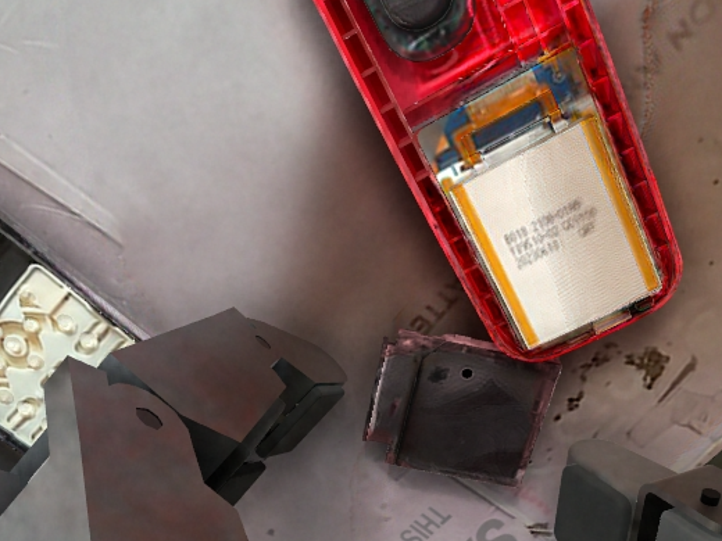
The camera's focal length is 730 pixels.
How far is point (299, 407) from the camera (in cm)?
15.7
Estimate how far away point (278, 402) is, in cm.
13.3
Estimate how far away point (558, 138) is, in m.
0.150
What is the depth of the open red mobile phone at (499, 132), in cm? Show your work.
Physical span: about 4.7 cm
Opposite edges: (405, 180), (616, 74)
Span in pixels = sqrt((616 - 405)^2 + (180 - 74)^2) = 236 px
Depth = focal length * physical span / span in pixels = 730 * 4.7 / 236 = 14.5 cm
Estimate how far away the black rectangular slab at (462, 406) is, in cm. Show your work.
Physical span: about 4.4 cm
Opposite edges: (373, 386), (542, 424)
Span in pixels = sqrt((542 - 373)^2 + (424 - 386)^2) = 173 px
Depth = focal length * physical span / span in pixels = 730 * 4.4 / 173 = 18.6 cm
